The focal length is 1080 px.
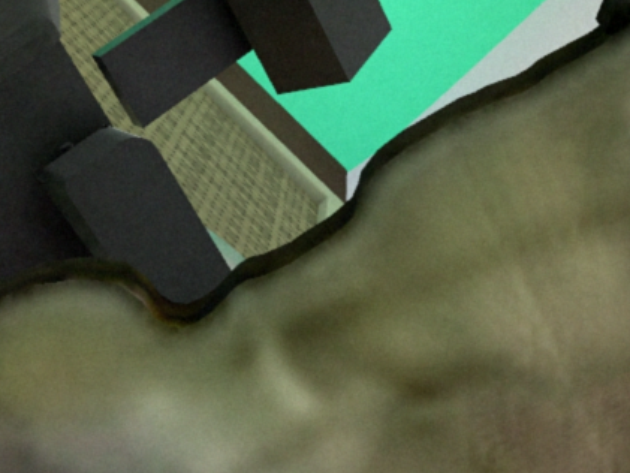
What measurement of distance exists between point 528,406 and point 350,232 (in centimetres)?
2.1

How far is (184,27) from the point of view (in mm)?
250

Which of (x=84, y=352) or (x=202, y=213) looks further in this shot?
(x=202, y=213)

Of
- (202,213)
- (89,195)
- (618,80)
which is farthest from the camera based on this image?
(202,213)

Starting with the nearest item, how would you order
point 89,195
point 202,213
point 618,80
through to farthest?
point 618,80
point 89,195
point 202,213

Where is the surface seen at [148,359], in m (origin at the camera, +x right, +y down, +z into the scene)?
(-0.013, 0.010, 0.086)

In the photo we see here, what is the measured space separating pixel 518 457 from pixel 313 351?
0.022 meters

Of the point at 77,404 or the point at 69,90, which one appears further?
the point at 69,90

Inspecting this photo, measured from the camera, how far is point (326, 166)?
1.632 m

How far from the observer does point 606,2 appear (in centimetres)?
8.2

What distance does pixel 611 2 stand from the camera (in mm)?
81

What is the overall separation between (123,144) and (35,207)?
0.029 m

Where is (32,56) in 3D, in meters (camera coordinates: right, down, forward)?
(-0.033, -0.021, 0.122)

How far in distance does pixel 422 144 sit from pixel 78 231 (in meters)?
0.151

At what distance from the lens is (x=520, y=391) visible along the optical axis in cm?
8.9

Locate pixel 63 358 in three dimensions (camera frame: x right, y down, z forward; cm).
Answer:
(-2.0, 1.0, 8.6)

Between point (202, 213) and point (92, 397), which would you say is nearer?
point (92, 397)

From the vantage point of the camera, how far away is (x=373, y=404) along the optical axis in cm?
8.8

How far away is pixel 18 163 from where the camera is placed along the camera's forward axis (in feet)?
0.729

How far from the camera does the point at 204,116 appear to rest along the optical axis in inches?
51.03

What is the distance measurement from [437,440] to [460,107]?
0.028 meters

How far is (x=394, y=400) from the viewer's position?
0.088 metres
